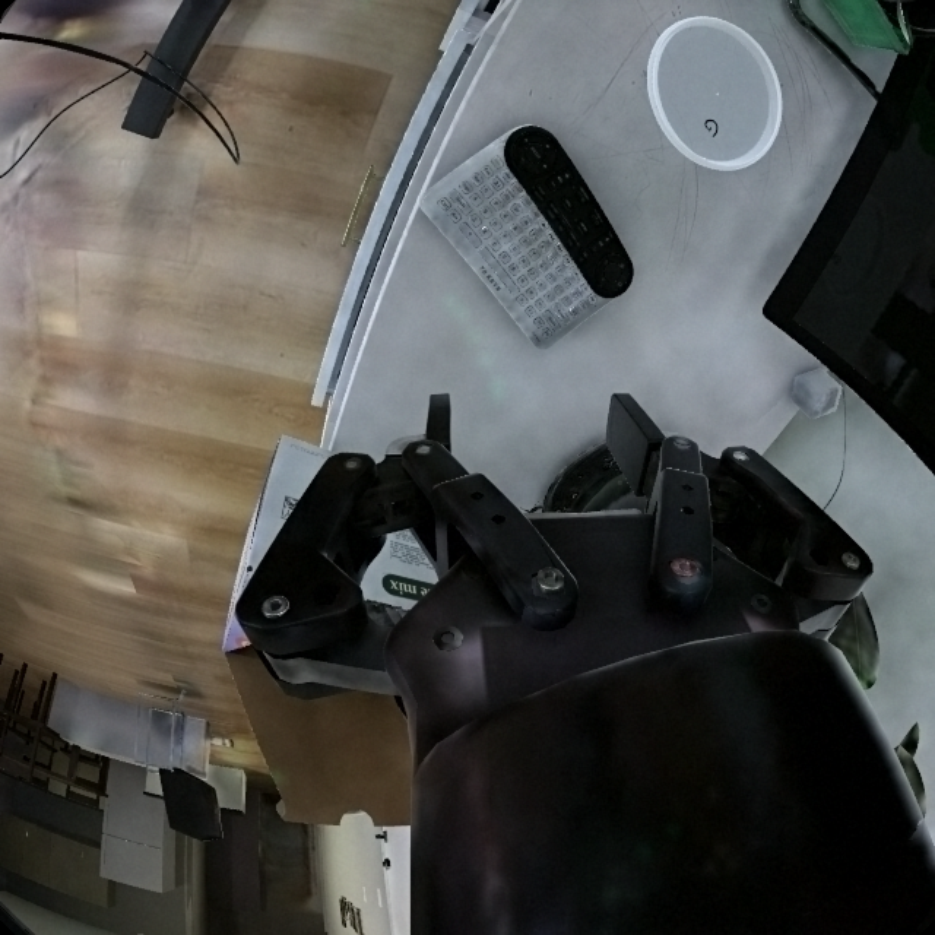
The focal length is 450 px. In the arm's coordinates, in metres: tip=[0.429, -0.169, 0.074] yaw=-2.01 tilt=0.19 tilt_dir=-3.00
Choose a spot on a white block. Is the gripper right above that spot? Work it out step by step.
White block: at (818, 390)
Going straight down, the gripper lands at: (469, 278)
Error right in the image ≈ 0.355 m
Error up in the image ≈ -0.082 m
Image right, in the arm's axes = (cos(yaw), sin(yaw)) = (cos(-2.01), sin(-2.01)) = (-0.425, -0.905)
Image up, in the arm's axes = (-sin(yaw), cos(yaw)) = (0.905, -0.425)
Move = error right * image right + error up * image up = 0.355 * (-0.425, -0.905) + (-0.082) * (0.905, -0.425) = (-0.225, -0.286) m
Target = tip + move = (0.429, -0.169) + (-0.225, -0.286) = (0.204, -0.455) m
Length of the move = sqrt((-0.225)^2 + (-0.286)^2) = 0.364 m
Lined up (within 0.02 m)? 0.364 >= 0.02, so no
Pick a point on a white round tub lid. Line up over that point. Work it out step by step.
White round tub lid: at (731, 132)
Going straight down, the gripper lands at: (469, 278)
Error right in the image ≈ 0.190 m
Error up in the image ≈ 0.129 m
Image right, in the arm's axes = (cos(yaw), sin(yaw)) = (cos(-2.01), sin(-2.01)) = (-0.425, -0.905)
Image up, in the arm's axes = (-sin(yaw), cos(yaw)) = (0.905, -0.425)
Move = error right * image right + error up * image up = 0.190 * (-0.425, -0.905) + 0.129 * (0.905, -0.425) = (0.036, -0.227) m
Target = tip + move = (0.429, -0.169) + (0.036, -0.227) = (0.465, -0.396) m
Length of the move = sqrt(0.036^2 + (-0.227)^2) = 0.230 m
Already lined up (within 0.02 m)? 0.230 >= 0.02, so no
